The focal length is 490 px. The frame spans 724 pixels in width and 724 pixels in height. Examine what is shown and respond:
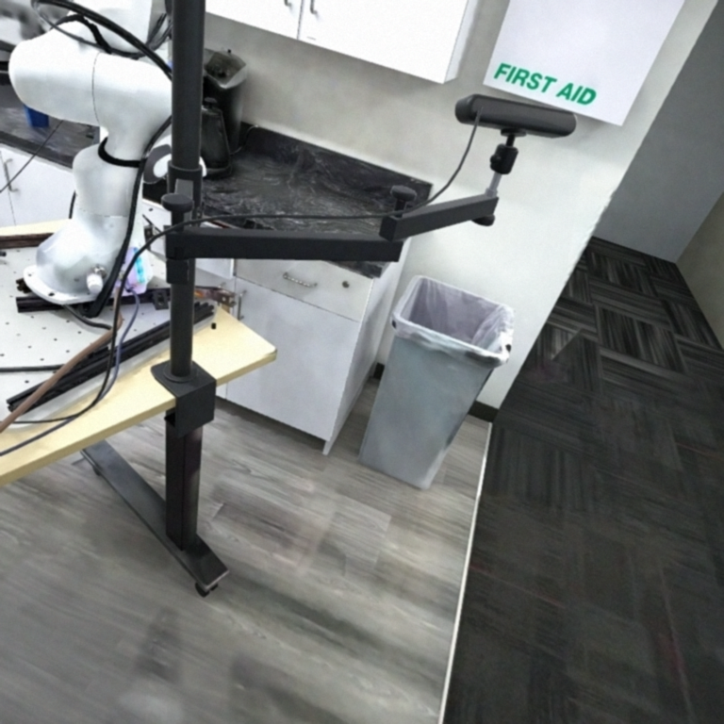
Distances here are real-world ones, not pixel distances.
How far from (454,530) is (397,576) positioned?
31.1 centimetres

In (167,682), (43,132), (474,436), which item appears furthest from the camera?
(474,436)

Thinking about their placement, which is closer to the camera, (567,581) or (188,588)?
(188,588)

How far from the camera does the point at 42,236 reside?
1.05m

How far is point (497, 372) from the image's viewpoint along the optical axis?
2202 millimetres

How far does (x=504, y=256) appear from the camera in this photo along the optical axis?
6.302 ft

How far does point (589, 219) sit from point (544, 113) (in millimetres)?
1275

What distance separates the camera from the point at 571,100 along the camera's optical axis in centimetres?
147.5

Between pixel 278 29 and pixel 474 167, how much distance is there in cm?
78.3

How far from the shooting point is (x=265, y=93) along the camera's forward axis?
1.88 meters

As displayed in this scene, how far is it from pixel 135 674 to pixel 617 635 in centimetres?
147.7

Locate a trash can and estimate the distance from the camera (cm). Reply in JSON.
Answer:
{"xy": [435, 398], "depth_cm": 167.2}

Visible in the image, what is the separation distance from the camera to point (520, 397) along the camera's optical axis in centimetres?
257.2

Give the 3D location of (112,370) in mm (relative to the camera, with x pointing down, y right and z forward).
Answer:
(13, -411, 812)

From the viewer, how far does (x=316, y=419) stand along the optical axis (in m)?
1.85

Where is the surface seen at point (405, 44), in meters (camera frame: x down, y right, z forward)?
(-0.886, 0.122, 1.377)

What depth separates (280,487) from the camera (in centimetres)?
179.3

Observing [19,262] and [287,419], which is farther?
[287,419]
